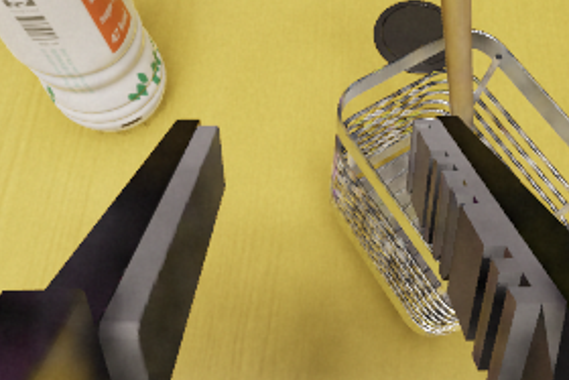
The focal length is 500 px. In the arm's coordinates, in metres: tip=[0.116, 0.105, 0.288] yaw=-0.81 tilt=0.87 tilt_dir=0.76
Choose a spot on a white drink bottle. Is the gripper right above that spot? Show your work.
White drink bottle: at (102, 80)
Where the gripper would land: (309, 317)
Offset right in the picture ≈ -0.101 m
Offset up in the picture ≈ 0.111 m
Picture right, in the arm's axes = (cos(yaw), sin(yaw)) = (cos(-0.81), sin(-0.81)) = (0.689, -0.724)
Picture up, in the arm's axes = (-sin(yaw), cos(yaw)) = (0.724, 0.689)
Move = offset right × picture right + offset up × picture up = -0.101 × (0.689, -0.724) + 0.111 × (0.724, 0.689) = (0.011, 0.150) m
New position = tip + move = (0.116, 0.105) + (0.011, 0.150) = (0.127, 0.255) m
Distance to move = √(0.011² + 0.150²) = 0.150 m
Lined up (within 0.02 m)? 0.150 ≥ 0.02, so no
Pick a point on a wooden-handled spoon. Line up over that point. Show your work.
Wooden-handled spoon: at (454, 15)
Where the gripper would land: (309, 317)
Offset right in the picture ≈ 0.054 m
Offset up in the picture ≈ 0.093 m
Picture right, in the arm's axes = (cos(yaw), sin(yaw)) = (cos(-0.81), sin(-0.81)) = (0.689, -0.724)
Picture up, in the arm's axes = (-sin(yaw), cos(yaw)) = (0.724, 0.689)
Move = offset right × picture right + offset up × picture up = 0.054 × (0.689, -0.724) + 0.093 × (0.724, 0.689) = (0.105, 0.025) m
New position = tip + move = (0.116, 0.105) + (0.105, 0.025) = (0.221, 0.130) m
Distance to move = √(0.105² + 0.025²) = 0.108 m
Lined up before the move (within 0.02 m)? 0.108 ≥ 0.02, so no
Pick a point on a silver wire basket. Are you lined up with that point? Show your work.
Silver wire basket: at (397, 226)
Where the gripper would land: (309, 317)
Offset right in the picture ≈ 0.048 m
Offset up in the picture ≈ 0.046 m
Picture right, in the arm's axes = (cos(yaw), sin(yaw)) = (cos(-0.81), sin(-0.81)) = (0.689, -0.724)
Picture up, in the arm's axes = (-sin(yaw), cos(yaw)) = (0.724, 0.689)
Move = offset right × picture right + offset up × picture up = 0.048 × (0.689, -0.724) + 0.046 × (0.724, 0.689) = (0.066, -0.003) m
New position = tip + move = (0.116, 0.105) + (0.066, -0.003) = (0.182, 0.102) m
Distance to move = √(0.066² + (-0.003)²) = 0.066 m
Lined up (within 0.02 m)? 0.066 ≥ 0.02, so no
